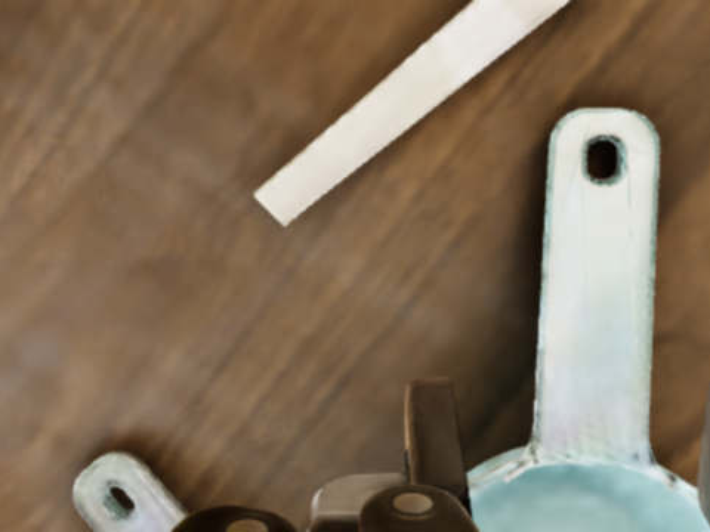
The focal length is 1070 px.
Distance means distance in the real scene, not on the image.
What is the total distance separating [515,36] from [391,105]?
1.13 inches

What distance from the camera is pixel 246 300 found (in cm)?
24.8

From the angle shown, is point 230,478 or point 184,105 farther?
point 230,478

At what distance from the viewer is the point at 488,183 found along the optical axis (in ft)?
0.769

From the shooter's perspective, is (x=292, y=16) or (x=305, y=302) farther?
(x=305, y=302)

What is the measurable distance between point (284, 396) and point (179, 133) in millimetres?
69

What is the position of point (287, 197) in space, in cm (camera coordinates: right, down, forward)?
(-1.5, -1.5, 23.3)

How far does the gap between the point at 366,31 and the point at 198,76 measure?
0.120 feet

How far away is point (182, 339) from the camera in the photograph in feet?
0.827

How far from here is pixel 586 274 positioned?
22.4cm

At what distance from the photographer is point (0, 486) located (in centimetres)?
27.1

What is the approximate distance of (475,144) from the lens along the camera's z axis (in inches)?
9.09

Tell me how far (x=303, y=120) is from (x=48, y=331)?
0.266 ft

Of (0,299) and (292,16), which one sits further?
(0,299)

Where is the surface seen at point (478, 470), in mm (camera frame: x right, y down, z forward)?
(27, 46, 238)

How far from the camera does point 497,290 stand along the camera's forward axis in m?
0.245

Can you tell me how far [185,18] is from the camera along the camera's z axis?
0.221 meters
